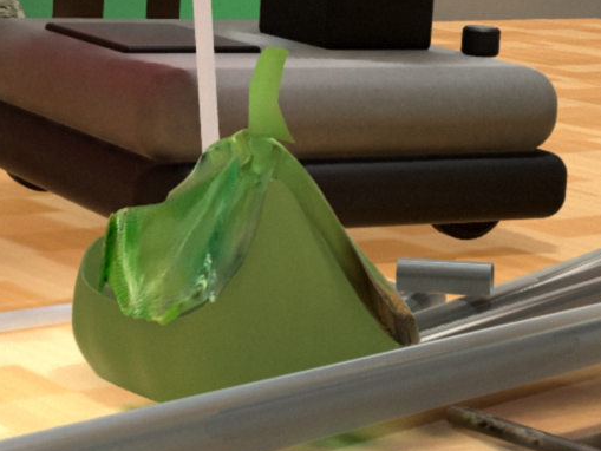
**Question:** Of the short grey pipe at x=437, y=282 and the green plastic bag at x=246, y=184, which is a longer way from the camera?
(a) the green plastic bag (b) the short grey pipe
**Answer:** b

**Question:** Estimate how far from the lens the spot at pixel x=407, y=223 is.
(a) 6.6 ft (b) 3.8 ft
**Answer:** a

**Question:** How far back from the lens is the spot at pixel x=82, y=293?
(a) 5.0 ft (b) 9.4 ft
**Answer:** a

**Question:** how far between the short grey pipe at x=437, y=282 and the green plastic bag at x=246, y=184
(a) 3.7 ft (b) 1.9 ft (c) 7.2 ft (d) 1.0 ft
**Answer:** d

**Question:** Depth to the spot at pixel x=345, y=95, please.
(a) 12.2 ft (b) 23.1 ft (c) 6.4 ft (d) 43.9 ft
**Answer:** c

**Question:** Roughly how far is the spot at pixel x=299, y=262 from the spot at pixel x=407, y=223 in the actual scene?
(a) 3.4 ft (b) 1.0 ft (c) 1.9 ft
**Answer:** c

